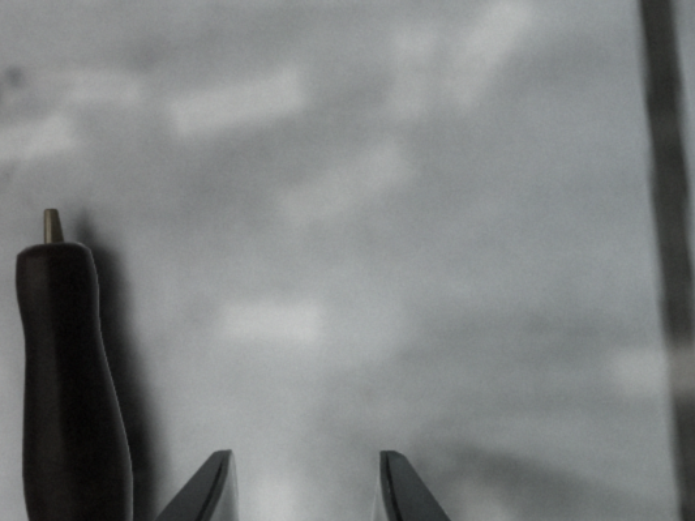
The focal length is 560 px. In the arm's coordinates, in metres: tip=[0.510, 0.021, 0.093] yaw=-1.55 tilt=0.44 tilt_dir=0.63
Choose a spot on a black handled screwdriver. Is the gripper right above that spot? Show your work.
Black handled screwdriver: at (82, 409)
Going straight down, the gripper lands at: (339, 426)
Offset right in the image ≈ -0.054 m
Offset up in the image ≈ 0.005 m
Image right, in the arm's axes = (cos(yaw), sin(yaw)) = (cos(-1.55), sin(-1.55)) = (0.021, -1.000)
Image up, in the arm's axes = (-sin(yaw), cos(yaw)) = (1.000, 0.021)
Move = offset right * image right + offset up * image up = -0.054 * (0.021, -1.000) + 0.005 * (1.000, 0.021) = (0.004, 0.054) m
Target = tip + move = (0.510, 0.021) + (0.004, 0.054) = (0.514, 0.075) m
Distance to move = sqrt(0.004^2 + 0.054^2) = 0.054 m
Lined up (within 0.02 m)? 0.054 >= 0.02, so no
